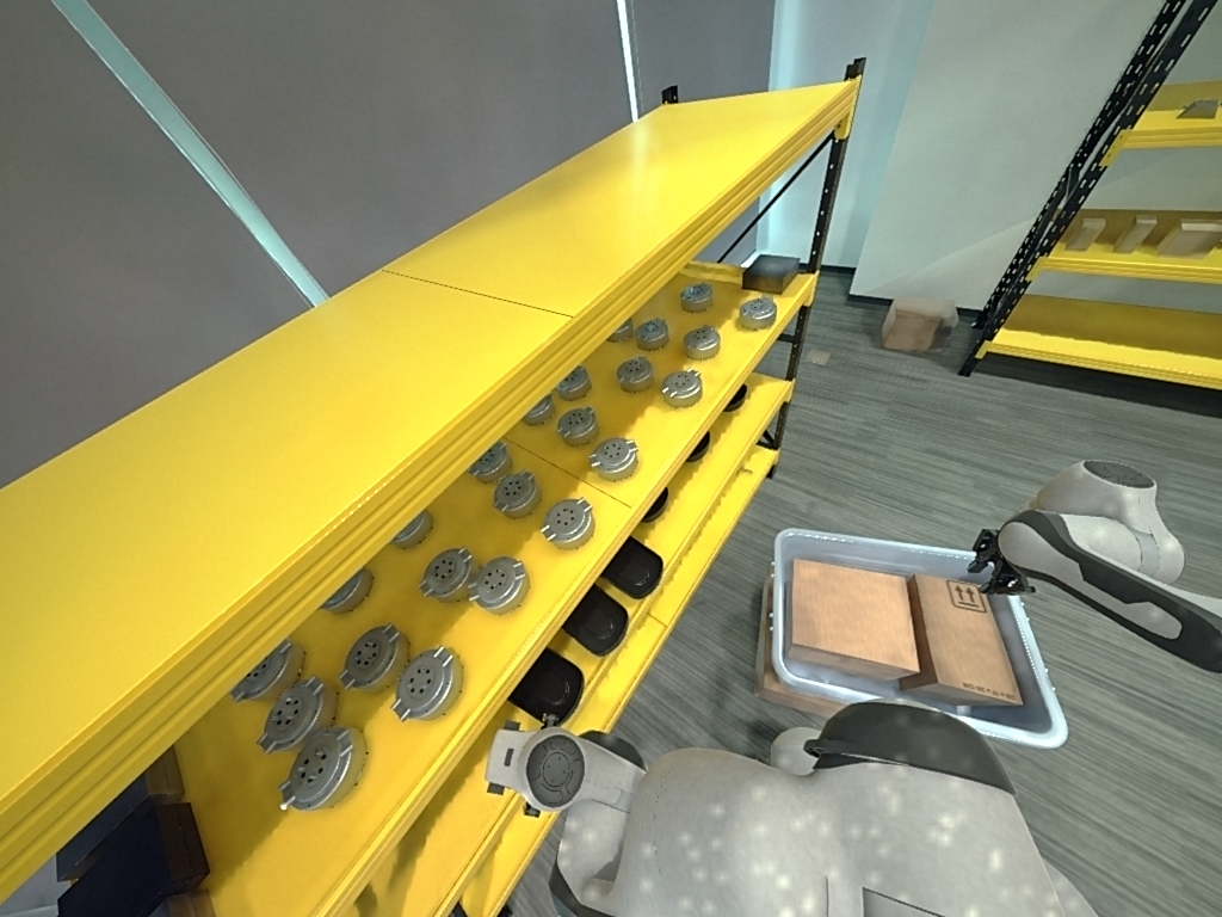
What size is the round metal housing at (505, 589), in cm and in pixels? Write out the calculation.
Real span ~ 9.6 cm
Edges: (481, 569), (522, 602)
Apparent span = sqrt((522 - 481)**2 + (602 - 569)**2) = 53 px
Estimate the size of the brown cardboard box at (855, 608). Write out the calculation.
Real span ~ 31.3 cm
Edges: (845, 672), (862, 569)
Apparent span = sqrt((862 - 845)**2 + (672 - 569)**2) = 104 px
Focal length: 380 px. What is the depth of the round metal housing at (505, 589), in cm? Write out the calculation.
Depth = focal length * real span / apparent span = 380 * 9.6 / 53 = 68.8 cm
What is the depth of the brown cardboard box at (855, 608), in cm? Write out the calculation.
Depth = focal length * real span / apparent span = 380 * 31.3 / 104 = 114.4 cm
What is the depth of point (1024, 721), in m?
0.88
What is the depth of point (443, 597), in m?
0.67
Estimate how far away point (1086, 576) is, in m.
0.48
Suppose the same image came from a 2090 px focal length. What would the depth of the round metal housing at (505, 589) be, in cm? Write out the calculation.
Depth = focal length * real span / apparent span = 2090 * 9.6 / 53 = 378.6 cm
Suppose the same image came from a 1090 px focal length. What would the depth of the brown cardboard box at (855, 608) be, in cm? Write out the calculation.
Depth = focal length * real span / apparent span = 1090 * 31.3 / 104 = 328.0 cm
